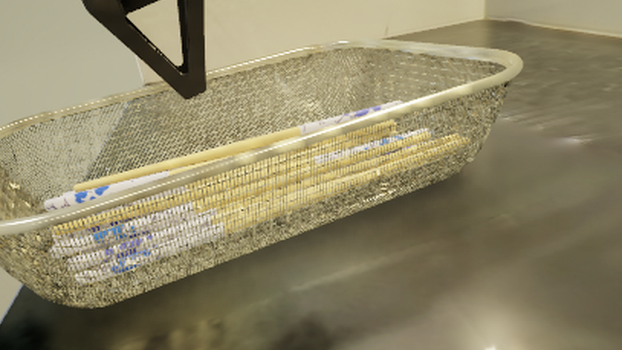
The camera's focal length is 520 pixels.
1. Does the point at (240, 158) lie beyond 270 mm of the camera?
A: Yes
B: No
B
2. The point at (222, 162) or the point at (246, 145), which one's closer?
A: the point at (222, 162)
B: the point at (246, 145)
A
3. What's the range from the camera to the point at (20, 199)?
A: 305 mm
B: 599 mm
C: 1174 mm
A
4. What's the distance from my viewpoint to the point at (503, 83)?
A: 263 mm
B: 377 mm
A
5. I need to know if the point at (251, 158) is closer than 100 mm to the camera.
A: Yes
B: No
B
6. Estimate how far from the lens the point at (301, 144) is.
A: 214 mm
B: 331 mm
A
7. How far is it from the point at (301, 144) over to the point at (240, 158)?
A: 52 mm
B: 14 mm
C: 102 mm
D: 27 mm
D
